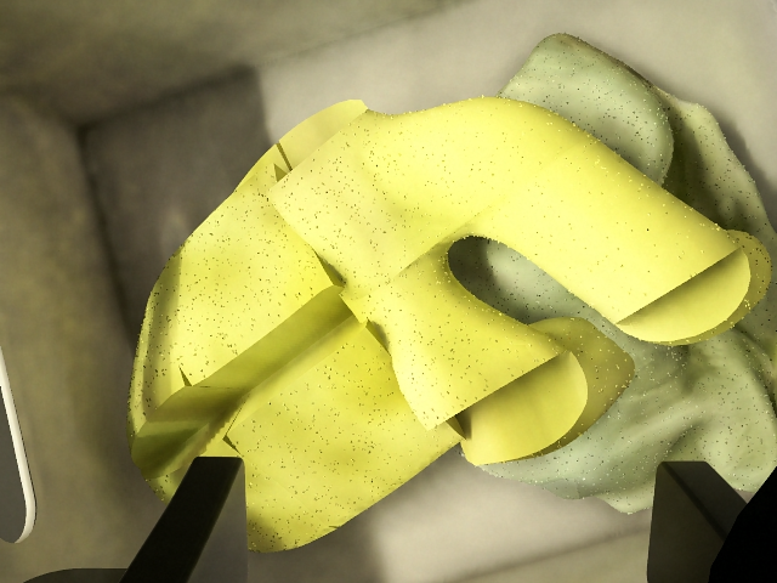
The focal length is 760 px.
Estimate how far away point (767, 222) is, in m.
0.325
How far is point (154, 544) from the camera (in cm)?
8.5
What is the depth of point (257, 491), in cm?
29.5
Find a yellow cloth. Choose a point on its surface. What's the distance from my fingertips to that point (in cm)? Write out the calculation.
Where the fingertips would meet: pixel (443, 504), depth ≈ 11.8 cm
Yellow cloth: pixel (288, 316), depth ≈ 27.4 cm
Ahead = object depth - fingertip depth = 27.4 - 11.8 = 15.6 cm
Right of the fingertips ≈ -4.5 cm
Down from the fingertips ≈ -2.4 cm
Distance = sqrt(ahead^2 + right^2 + down^2) = sqrt(15.6^2 + (-4.5)^2 + (-2.4)^2) = 16.4 cm
